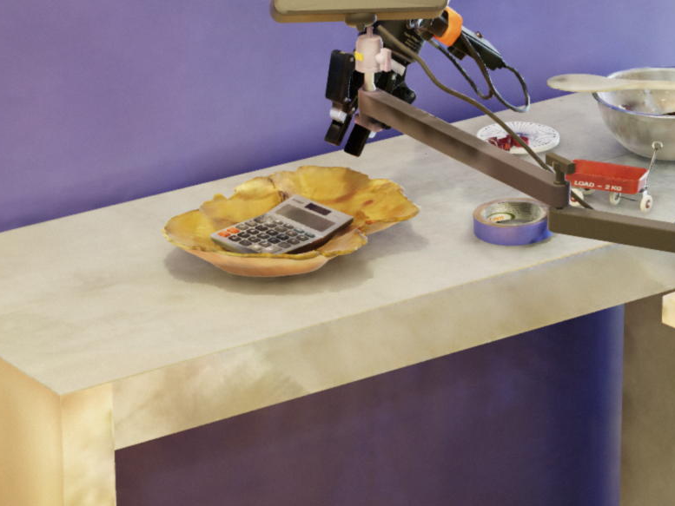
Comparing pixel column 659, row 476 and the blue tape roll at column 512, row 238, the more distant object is pixel column 659, row 476.
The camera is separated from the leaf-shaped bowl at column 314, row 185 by four hundred eleven centimetres.
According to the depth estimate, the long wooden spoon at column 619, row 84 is four hundred twenty-nine centimetres from the camera.
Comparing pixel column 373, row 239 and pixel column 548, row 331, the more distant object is pixel column 548, row 331.
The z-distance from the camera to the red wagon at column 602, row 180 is four hundred eleven centimetres.
